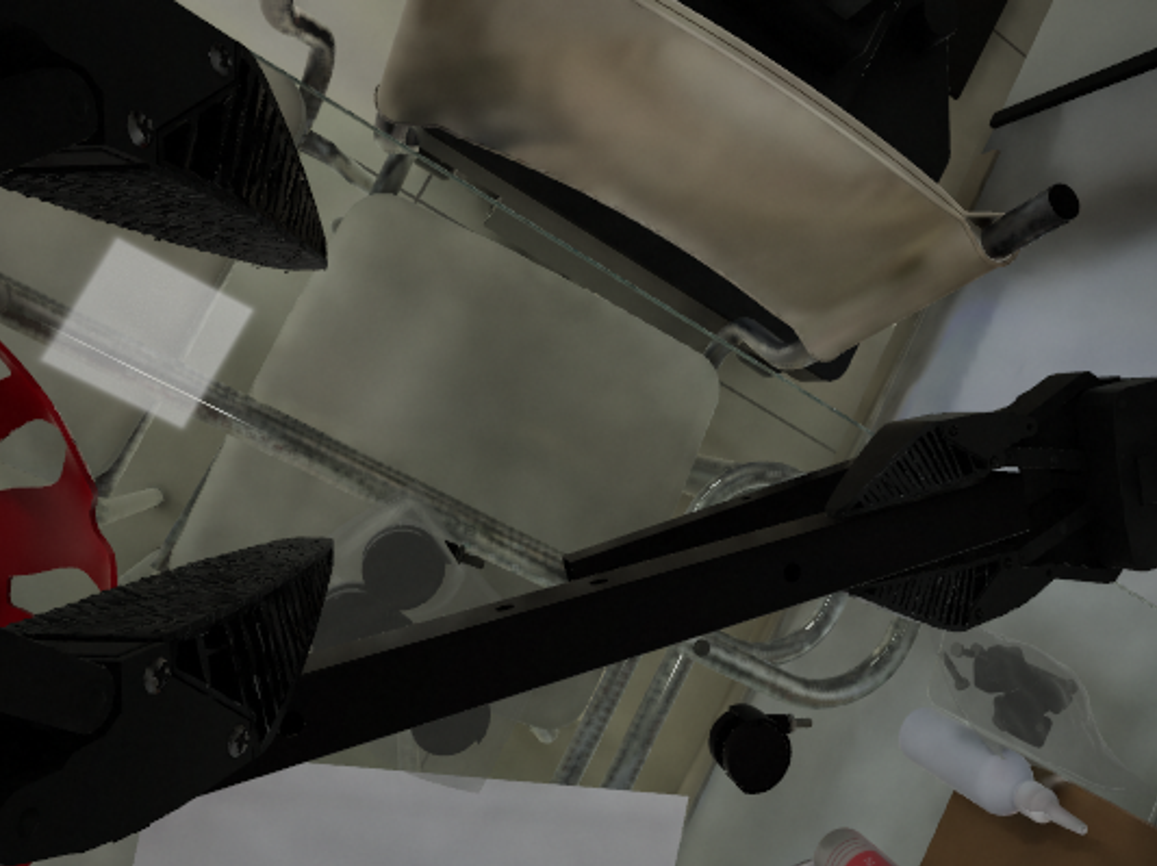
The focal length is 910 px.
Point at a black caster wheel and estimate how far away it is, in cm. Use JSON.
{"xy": [765, 743], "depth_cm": 53.5}
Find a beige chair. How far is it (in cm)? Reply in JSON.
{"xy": [817, 250], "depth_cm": 59.4}
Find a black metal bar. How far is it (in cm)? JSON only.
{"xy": [498, 637], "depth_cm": 28.1}
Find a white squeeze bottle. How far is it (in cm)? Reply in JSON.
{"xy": [938, 745], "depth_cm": 56.5}
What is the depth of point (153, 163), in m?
0.12
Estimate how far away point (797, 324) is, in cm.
67.4
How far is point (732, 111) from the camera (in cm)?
51.6
